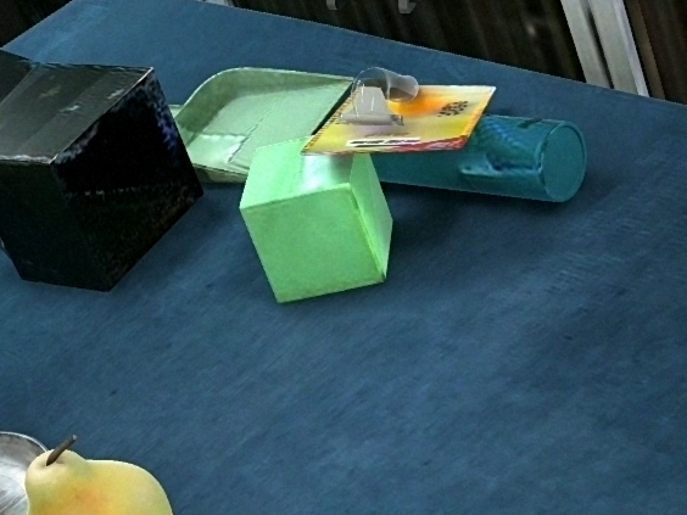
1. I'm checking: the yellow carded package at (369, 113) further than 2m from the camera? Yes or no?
no
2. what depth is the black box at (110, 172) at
1.180m
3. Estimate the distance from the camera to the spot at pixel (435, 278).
1.078m
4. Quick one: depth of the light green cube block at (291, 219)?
1.077m
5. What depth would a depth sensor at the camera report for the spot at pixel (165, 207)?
1.223m
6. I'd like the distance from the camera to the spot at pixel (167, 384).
1.083m
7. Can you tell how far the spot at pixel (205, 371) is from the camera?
1.080m
